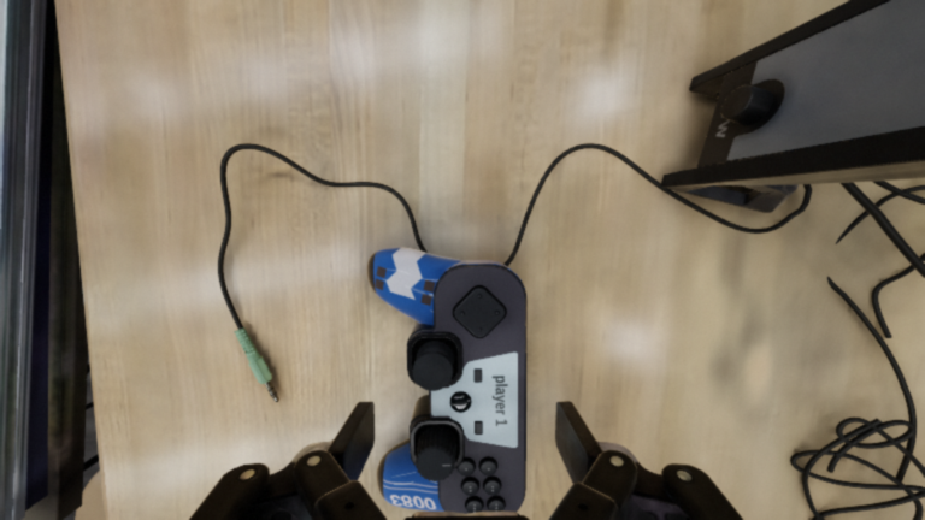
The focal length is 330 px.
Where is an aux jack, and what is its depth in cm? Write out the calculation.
Location: (259, 361)
Edges: (238, 329), (278, 401)
Apparent span = sqrt((278 - 238)^2 + (401 - 329)^2) = 82 px
Actual span ≈ 5.1 cm
Distance = focal length * actual span / apparent span = 330 * 5.1 / 82 = 20.5 cm
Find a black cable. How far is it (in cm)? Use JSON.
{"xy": [375, 184], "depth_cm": 19.3}
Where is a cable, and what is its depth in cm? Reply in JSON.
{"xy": [860, 432], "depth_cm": 19.5}
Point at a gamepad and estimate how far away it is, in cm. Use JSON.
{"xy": [465, 380], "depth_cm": 16.6}
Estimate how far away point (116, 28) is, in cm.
18.6
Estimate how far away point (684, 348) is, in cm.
20.8
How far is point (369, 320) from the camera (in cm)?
20.5
